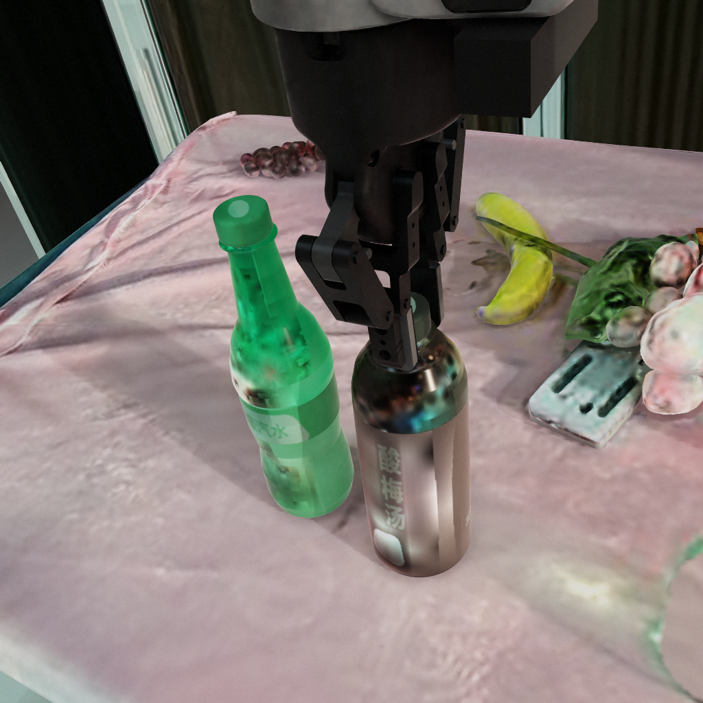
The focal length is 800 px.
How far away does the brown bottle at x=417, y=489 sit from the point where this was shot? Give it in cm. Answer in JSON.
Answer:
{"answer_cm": 44.1}
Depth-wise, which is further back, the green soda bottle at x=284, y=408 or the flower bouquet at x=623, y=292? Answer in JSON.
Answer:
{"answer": "flower bouquet"}
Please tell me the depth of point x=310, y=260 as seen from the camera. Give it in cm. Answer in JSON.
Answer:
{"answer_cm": 31.6}
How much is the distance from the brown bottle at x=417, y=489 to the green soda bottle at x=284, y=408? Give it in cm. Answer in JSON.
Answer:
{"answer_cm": 9.2}
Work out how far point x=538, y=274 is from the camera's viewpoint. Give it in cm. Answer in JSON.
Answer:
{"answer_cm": 66.4}
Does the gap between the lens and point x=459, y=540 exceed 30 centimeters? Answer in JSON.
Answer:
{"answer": true}
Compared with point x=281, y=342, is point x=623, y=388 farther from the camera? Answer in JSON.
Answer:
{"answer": true}
